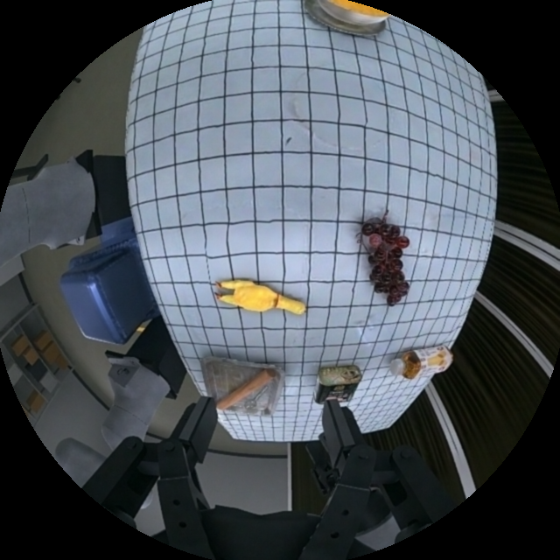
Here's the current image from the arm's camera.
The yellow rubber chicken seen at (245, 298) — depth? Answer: 0.281 meters.
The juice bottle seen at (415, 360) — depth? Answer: 0.341 meters.
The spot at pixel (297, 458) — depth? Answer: 0.801 meters.
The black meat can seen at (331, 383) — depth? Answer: 0.356 meters.
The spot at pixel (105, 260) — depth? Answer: 0.335 meters.
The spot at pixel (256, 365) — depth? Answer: 0.366 meters.
